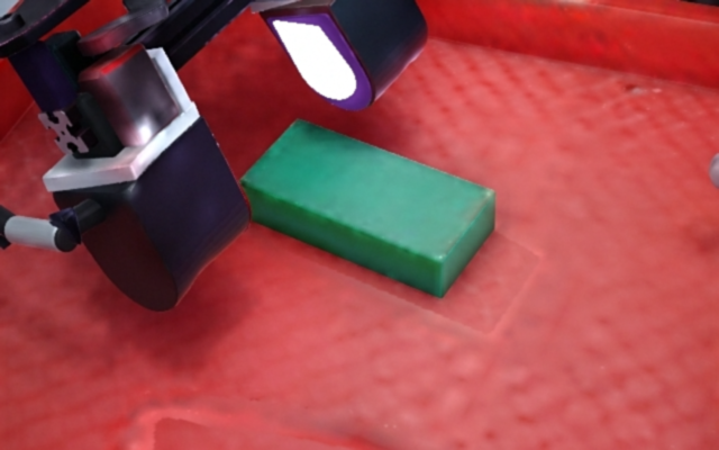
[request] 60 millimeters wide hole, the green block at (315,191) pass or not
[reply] yes
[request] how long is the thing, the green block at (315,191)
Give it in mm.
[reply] 63
